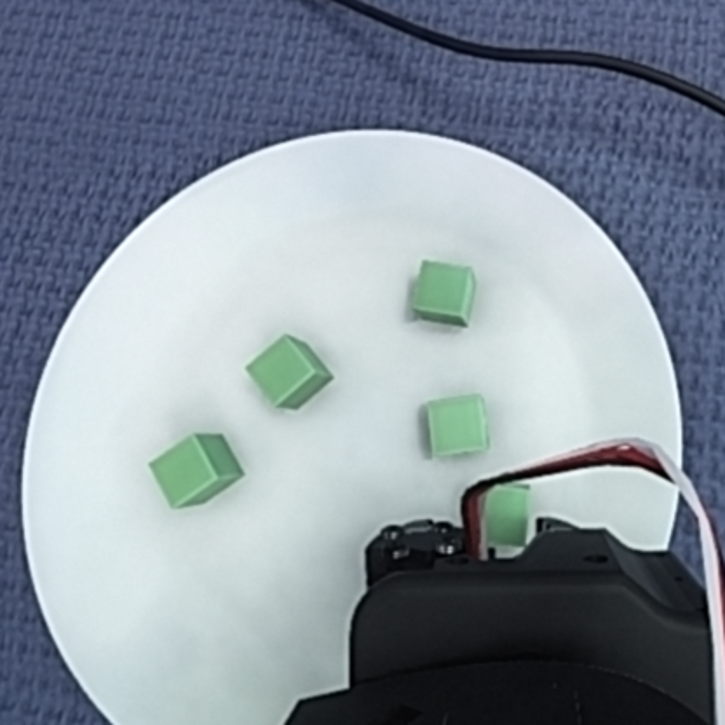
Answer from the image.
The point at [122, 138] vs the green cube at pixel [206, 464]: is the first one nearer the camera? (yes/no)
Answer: No
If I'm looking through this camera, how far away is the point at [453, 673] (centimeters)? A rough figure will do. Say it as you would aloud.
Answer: Nine centimetres
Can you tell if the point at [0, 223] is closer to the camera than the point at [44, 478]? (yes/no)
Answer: No
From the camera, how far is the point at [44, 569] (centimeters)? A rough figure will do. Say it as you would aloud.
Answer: Twenty-six centimetres
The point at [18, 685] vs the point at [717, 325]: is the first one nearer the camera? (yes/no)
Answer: No
